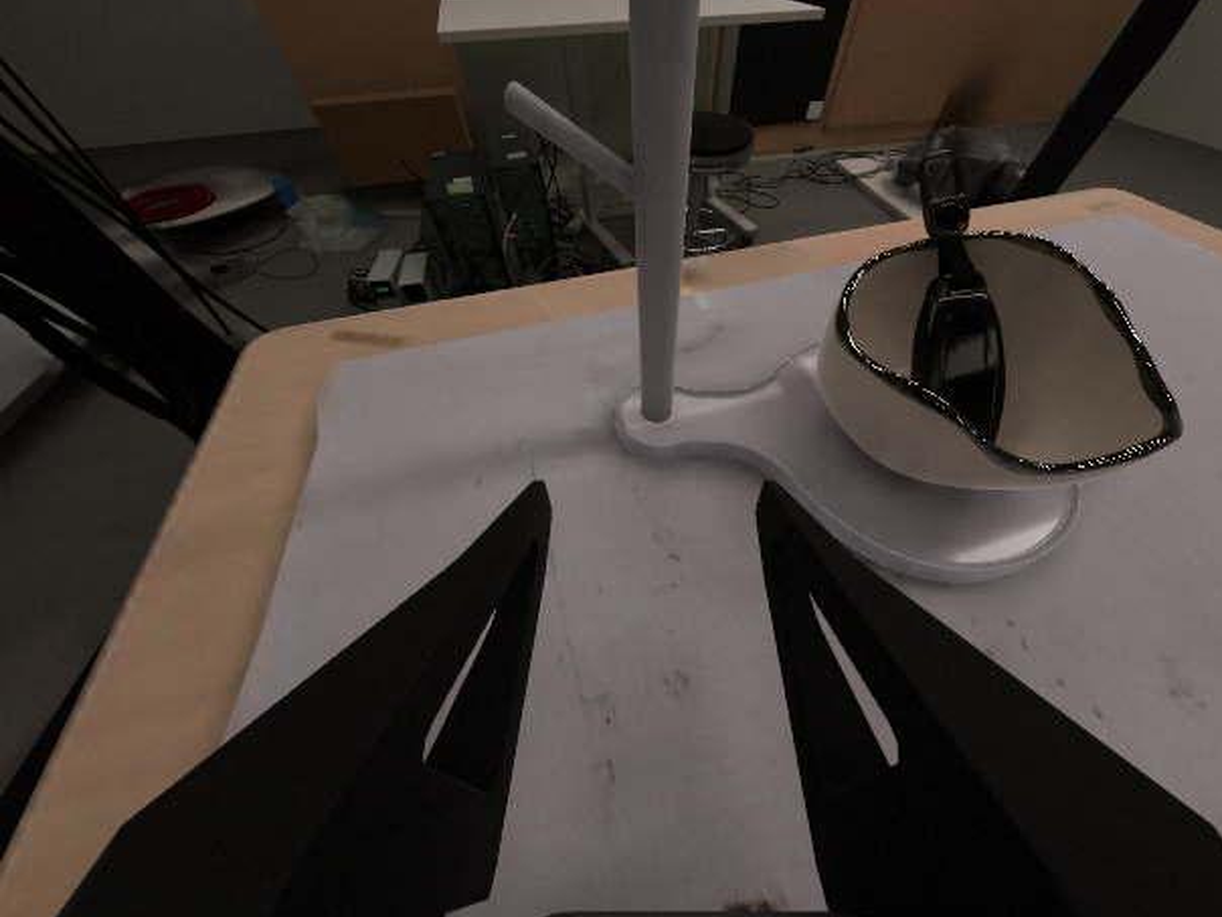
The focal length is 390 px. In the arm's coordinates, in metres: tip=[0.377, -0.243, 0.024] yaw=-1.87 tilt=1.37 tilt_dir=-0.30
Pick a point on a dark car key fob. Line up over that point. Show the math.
Dark car key fob: pixel (962, 341)
Where the gripper would land: (652, 594)
Error right in the image ≈ 0.151 m
Error up in the image ≈ 0.100 m
Image right, in the arm's axes = (cos(yaw), sin(yaw)) = (cos(-1.87), sin(-1.87)) = (-0.295, -0.956)
Image up, in the arm's axes = (-sin(yaw), cos(yaw)) = (0.956, -0.295)
Move = error right × image right + error up × image up = 0.151 × (-0.295, -0.956) + 0.100 × (0.956, -0.295) = (0.051, -0.174) m
New position = tip + move = (0.377, -0.243) + (0.051, -0.174) = (0.428, -0.417) m
Length of the move = √(0.051² + (-0.174)²) = 0.181 m
Already lined up (within 0.02 m)? 0.181 ≥ 0.02, so no
